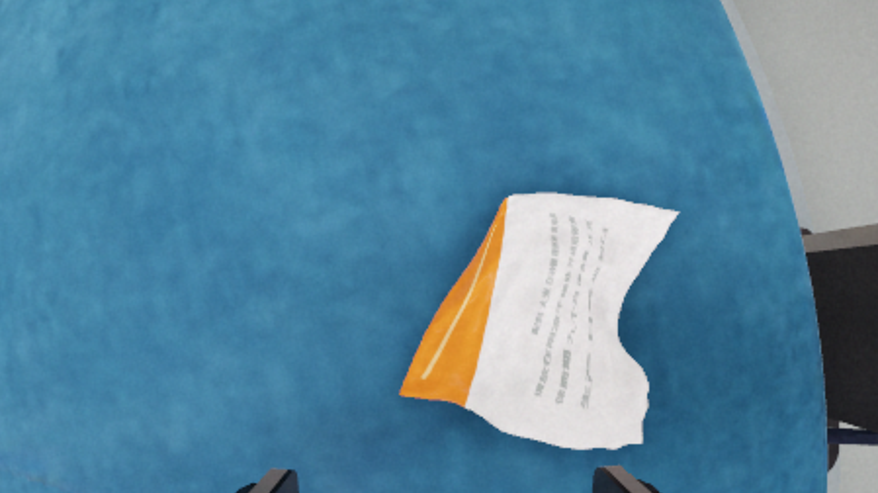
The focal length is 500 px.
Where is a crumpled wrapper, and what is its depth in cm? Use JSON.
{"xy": [532, 353], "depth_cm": 17.1}
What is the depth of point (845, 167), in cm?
96.3
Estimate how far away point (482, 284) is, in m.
0.18
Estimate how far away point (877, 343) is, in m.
0.24
